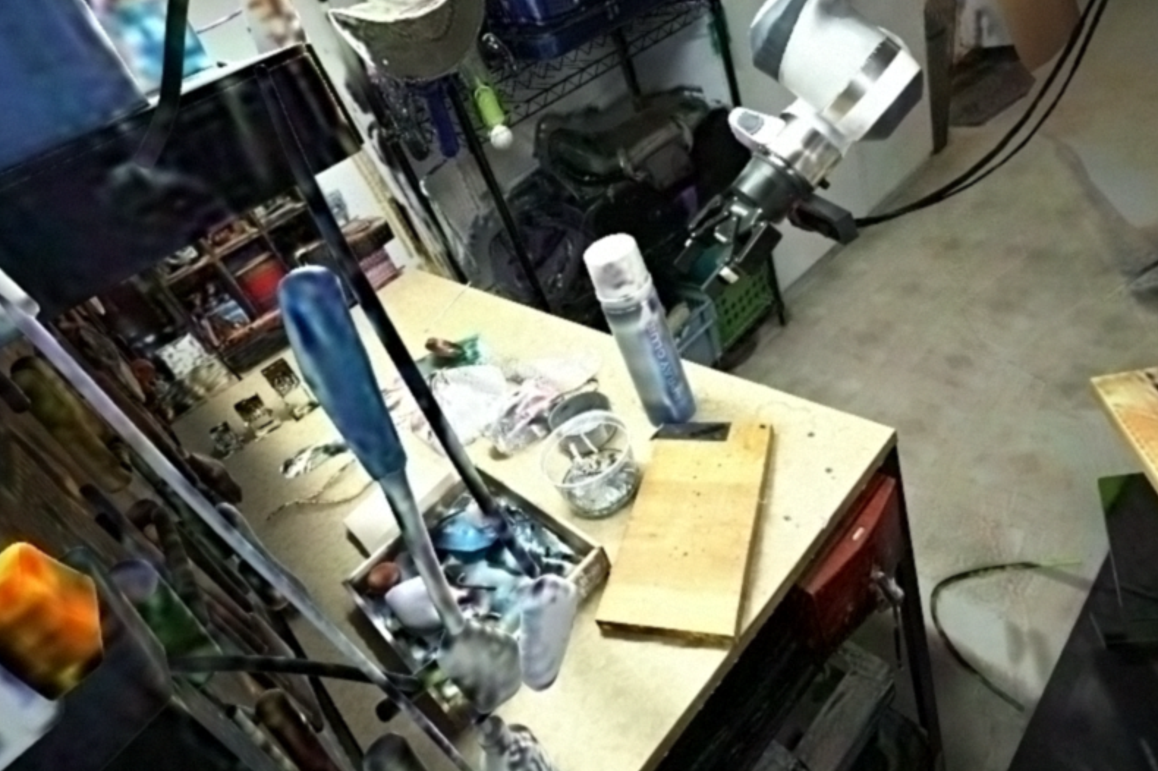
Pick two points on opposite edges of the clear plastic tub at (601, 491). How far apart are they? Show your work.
True span ≈ 10.9 cm
Opposite edges: (560, 494), (630, 428)
Span in the image = √((630 − 560)² + (494 − 428)²) = 96 px
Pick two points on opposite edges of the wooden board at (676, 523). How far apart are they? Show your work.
True span ≈ 14.1 cm
Opposite edges: (630, 514), (756, 539)
Span in the image = √((756 − 630)² + (539 − 514)²) = 128 px
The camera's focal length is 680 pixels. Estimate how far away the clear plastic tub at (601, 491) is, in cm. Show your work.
Depth = focal length × true span ÷ span in the image = 680 × 10.9 ÷ 96 = 77.2 cm
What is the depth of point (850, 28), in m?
0.65
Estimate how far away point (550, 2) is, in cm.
160.0
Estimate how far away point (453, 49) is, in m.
1.37
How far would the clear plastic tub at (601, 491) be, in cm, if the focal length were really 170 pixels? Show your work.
Depth = focal length × true span ÷ span in the image = 170 × 10.9 ÷ 96 = 19.3 cm
